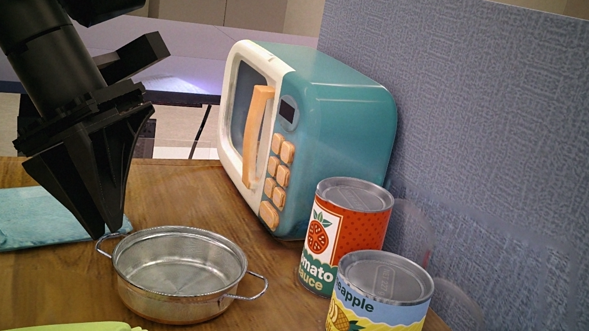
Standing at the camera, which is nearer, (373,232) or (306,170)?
(373,232)

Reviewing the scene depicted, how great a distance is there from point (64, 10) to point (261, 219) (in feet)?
0.859

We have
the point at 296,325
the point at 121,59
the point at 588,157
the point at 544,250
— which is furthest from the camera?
the point at 121,59

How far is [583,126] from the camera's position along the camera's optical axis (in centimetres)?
34.2

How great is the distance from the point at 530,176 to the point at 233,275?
0.237 meters

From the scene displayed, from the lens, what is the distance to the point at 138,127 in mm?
466

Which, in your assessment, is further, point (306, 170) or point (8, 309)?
point (306, 170)

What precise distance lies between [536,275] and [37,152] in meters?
0.368

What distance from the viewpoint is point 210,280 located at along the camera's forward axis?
0.451 meters

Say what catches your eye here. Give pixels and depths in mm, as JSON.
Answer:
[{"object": "silver metal pot", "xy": [187, 275], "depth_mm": 453}]

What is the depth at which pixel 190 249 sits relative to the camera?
46.8 centimetres

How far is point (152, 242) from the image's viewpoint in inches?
17.88

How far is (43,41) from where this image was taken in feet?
1.369

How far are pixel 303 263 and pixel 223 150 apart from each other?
245 mm

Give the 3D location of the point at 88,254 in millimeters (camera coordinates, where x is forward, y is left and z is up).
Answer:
(459, 171, -73)

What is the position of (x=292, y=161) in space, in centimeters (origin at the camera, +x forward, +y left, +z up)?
(49.8, 0.2, 0.3)

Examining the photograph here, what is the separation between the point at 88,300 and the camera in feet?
1.325

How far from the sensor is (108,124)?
42.6 cm
